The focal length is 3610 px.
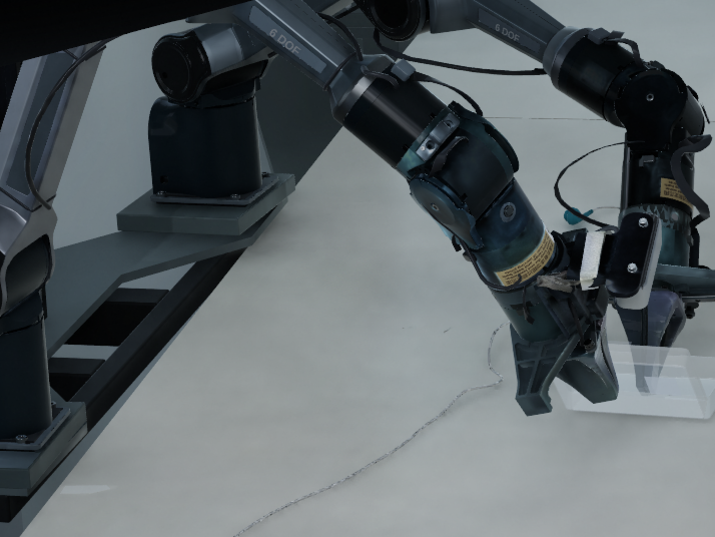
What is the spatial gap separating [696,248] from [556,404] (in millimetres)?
170

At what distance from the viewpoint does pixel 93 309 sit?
9.894 ft

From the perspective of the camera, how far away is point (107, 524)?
2.570m

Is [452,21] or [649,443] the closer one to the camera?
[649,443]

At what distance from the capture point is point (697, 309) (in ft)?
9.399

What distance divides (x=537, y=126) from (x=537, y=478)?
95.0cm

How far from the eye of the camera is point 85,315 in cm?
299.5

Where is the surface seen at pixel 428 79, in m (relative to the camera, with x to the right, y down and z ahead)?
(0.048, -0.129, 2.471)

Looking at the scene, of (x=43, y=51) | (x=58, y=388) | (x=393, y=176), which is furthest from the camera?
(x=393, y=176)

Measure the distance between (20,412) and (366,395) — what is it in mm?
300

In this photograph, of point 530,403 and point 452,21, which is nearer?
point 530,403

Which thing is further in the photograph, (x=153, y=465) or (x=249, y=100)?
(x=249, y=100)

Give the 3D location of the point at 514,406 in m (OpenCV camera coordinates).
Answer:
(0.120, 0.105, 2.767)

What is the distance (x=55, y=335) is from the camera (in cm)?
293.9

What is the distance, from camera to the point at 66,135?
2587mm

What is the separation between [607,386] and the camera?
2.597 meters

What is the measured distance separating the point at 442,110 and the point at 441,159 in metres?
0.042

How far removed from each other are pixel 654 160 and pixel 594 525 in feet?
1.267

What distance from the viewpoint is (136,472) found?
8.750ft

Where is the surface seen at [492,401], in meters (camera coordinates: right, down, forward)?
(0.104, 0.102, 2.780)

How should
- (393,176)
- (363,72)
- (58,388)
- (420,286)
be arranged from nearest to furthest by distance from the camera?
(363,72) < (58,388) < (420,286) < (393,176)

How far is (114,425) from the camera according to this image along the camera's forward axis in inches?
108.89

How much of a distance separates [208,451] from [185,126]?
557 mm
